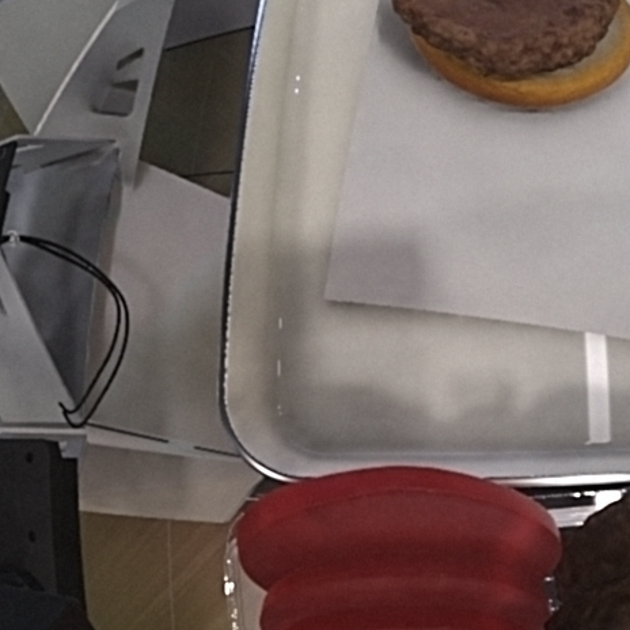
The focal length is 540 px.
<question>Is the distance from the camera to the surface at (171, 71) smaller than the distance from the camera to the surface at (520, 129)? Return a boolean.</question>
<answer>false</answer>
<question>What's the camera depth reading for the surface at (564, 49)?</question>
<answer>It's 6.6 inches away.</answer>
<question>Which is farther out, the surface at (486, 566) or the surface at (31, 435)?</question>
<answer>The surface at (31, 435) lies farther out.</answer>
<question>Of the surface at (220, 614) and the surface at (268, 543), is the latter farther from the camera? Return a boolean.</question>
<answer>false</answer>
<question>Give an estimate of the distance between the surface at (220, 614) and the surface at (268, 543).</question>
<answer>It's about 41.3 inches.</answer>
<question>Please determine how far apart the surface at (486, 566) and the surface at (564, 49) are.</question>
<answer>Around 6.9 inches, point to point.</answer>
